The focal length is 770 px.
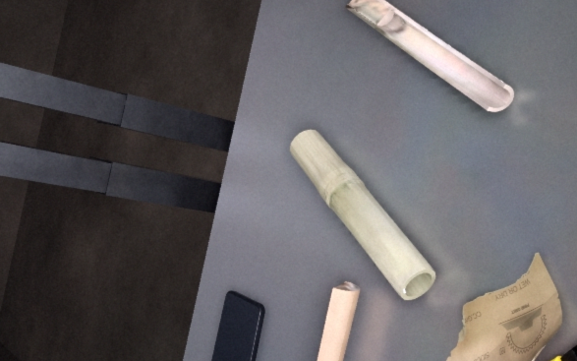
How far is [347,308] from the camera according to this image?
2.611ft

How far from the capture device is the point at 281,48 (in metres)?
0.997

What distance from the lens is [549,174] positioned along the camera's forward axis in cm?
66.9

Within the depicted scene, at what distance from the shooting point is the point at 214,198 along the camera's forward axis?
1143 millimetres

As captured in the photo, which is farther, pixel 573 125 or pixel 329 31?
pixel 329 31

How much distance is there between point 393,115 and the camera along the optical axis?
824 millimetres

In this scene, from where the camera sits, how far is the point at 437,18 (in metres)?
0.799

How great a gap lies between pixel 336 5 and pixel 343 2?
0.012m

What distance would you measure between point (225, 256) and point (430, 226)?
343 millimetres

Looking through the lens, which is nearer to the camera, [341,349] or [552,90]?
[552,90]

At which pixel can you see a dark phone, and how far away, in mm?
[237,350], 948 mm

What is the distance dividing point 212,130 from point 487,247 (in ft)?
1.733

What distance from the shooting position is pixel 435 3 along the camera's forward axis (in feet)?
2.639

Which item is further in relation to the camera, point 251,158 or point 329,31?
point 251,158

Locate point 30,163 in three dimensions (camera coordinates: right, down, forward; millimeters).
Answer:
(-323, -21, 968)

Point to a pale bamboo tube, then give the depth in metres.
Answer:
(411, 283), 0.756 metres

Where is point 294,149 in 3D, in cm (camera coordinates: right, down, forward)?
(0.7, -3.6, 87.9)

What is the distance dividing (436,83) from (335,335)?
280mm

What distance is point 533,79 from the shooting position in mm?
698

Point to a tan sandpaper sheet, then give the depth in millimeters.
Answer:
(503, 317), 679 millimeters
